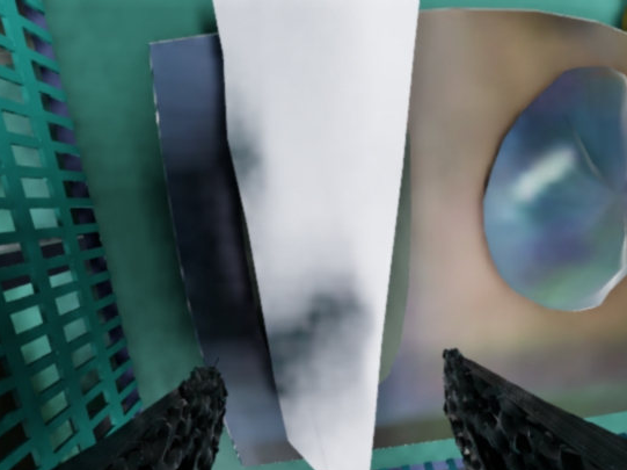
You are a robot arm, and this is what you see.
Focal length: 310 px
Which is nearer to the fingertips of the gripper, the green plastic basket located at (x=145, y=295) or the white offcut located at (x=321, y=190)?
the white offcut
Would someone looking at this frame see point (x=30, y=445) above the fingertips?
no
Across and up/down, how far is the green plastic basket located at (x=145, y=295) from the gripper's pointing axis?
left: 10.4 cm and down: 2.0 cm
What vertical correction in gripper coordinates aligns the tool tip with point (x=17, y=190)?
up: 4.5 cm
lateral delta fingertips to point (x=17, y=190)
left: 13.2 cm
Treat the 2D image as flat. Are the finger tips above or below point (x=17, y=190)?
below
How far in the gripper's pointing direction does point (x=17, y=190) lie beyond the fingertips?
6.4 cm
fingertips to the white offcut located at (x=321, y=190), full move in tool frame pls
left: 0.2 cm, up: 4.8 cm and forward: 4.1 cm
